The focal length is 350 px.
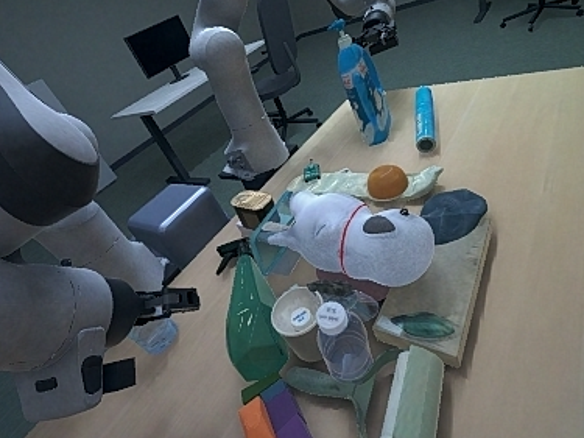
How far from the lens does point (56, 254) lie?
0.632m

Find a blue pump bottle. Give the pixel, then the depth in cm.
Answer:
(369, 120), 85.7 cm

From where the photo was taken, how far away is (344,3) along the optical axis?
104.8cm

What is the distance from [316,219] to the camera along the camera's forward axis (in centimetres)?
50.3

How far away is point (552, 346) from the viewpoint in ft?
1.322

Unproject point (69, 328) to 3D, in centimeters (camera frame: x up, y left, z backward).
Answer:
(-8.9, 18.6, -30.3)

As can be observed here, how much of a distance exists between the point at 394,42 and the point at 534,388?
3.192 feet

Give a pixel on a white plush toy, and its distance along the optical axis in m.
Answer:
(335, 220), 0.487 m

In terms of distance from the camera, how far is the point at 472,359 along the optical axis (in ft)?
1.396

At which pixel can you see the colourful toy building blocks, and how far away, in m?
(282, 437), 0.413 m

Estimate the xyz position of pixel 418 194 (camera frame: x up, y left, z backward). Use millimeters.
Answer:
(51, -240, -648)

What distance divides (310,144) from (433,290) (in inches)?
25.83

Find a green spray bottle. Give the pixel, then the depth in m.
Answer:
(262, 354), 0.477 m

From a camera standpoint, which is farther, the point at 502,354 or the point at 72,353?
the point at 502,354

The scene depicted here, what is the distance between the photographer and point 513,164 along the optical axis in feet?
2.112

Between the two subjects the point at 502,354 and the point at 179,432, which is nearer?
the point at 502,354

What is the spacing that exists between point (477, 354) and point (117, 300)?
0.413 meters

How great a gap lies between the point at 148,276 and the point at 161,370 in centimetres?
20.4

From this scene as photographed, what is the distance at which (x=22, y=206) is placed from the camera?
25.9 centimetres

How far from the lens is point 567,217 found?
51.6cm

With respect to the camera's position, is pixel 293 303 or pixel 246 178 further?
pixel 246 178
